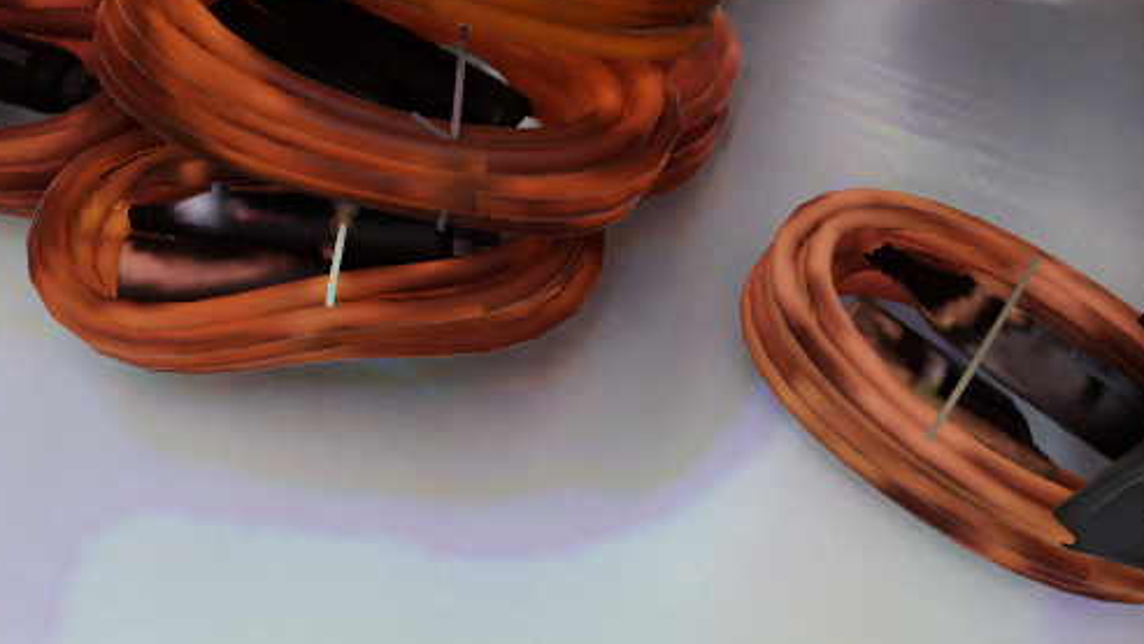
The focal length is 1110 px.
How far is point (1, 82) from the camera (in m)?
0.312
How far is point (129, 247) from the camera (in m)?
0.291
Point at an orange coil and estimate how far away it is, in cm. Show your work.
Pixel: (1082, 373)
Endpoints: (918, 518), (1069, 265)
Apparent span = √((1069 − 918)² + (518 − 265)²) = 295 px
Real span ≈ 8.6 cm
Distance from the camera = focal length × real span / apparent span = 1110 × 8.6 / 295 = 32.4 cm
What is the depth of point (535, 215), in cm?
27.3
